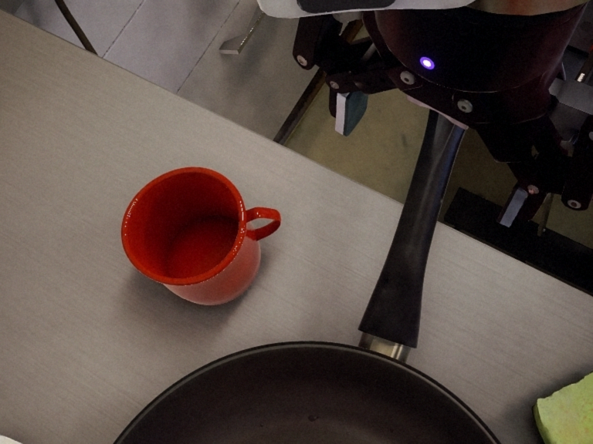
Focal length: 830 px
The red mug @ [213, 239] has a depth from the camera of 66.3 cm.
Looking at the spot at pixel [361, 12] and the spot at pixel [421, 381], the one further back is the spot at pixel [421, 381].
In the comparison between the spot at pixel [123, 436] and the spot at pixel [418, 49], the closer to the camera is the spot at pixel [418, 49].
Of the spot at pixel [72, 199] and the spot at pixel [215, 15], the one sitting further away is the spot at pixel [215, 15].
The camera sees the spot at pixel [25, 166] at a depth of 72.4 cm.
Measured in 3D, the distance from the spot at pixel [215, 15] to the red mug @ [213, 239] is 64.2 cm.
